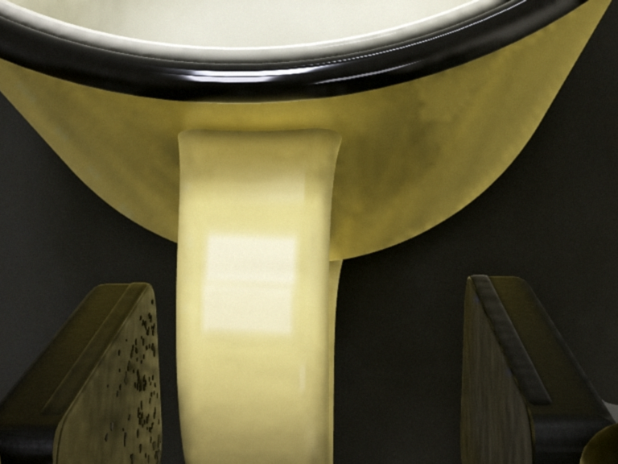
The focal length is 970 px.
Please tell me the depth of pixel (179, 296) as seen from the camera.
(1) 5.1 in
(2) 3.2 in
2
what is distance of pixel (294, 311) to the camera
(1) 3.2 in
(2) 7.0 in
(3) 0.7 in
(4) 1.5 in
1
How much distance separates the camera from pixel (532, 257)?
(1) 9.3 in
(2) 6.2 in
2
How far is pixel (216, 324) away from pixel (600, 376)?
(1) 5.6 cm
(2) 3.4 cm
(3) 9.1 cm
3
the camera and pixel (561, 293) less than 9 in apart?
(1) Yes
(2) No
1
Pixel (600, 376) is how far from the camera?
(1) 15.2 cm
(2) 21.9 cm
1
